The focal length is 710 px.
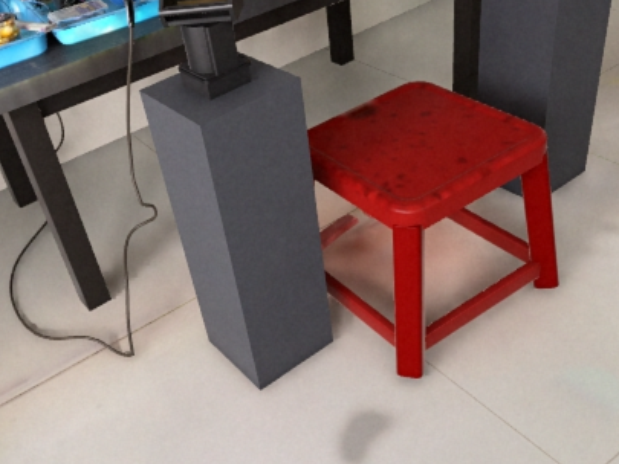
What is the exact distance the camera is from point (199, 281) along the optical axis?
1014mm

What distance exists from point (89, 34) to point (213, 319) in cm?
45.0

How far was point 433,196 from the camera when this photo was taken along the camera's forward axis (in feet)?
2.951

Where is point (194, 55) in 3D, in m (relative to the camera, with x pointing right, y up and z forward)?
(-0.129, 0.197, 0.792)

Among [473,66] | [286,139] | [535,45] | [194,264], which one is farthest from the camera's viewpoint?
[473,66]

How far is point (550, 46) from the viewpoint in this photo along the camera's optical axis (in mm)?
1134

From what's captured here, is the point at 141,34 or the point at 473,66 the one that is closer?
the point at 141,34

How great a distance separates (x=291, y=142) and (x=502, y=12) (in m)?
0.516

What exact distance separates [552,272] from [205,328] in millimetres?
536

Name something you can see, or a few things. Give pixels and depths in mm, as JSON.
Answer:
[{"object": "red plastic stool", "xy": [427, 147], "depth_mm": 995}]

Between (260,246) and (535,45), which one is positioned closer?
(260,246)

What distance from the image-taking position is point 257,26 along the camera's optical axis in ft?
3.815

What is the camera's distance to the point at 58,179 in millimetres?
1061

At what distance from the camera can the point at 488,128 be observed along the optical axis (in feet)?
3.331

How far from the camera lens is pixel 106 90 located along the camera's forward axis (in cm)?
105.6

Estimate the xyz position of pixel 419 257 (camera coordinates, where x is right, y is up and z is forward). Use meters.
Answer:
(0.138, -0.032, 0.915)

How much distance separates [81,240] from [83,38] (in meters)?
0.323

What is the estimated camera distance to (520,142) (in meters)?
0.975
